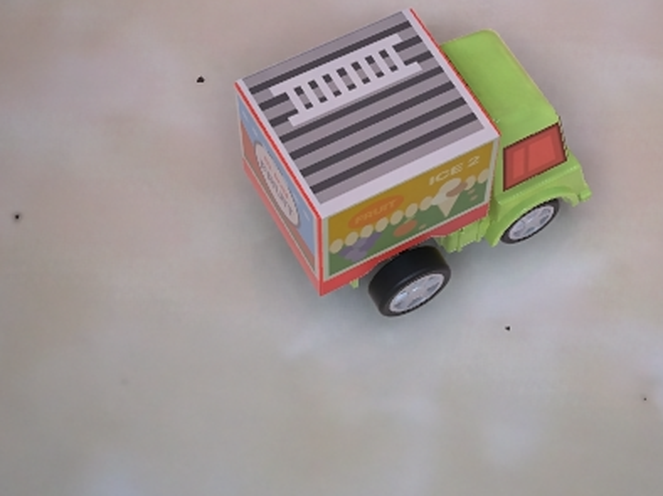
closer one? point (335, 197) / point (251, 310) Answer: point (335, 197)
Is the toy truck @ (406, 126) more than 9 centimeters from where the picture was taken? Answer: Yes
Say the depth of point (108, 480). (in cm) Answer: 21.3
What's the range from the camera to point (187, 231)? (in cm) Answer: 23.2
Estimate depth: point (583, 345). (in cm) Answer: 22.3
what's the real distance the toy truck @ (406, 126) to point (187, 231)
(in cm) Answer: 4.9
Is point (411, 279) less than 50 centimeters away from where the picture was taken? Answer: Yes
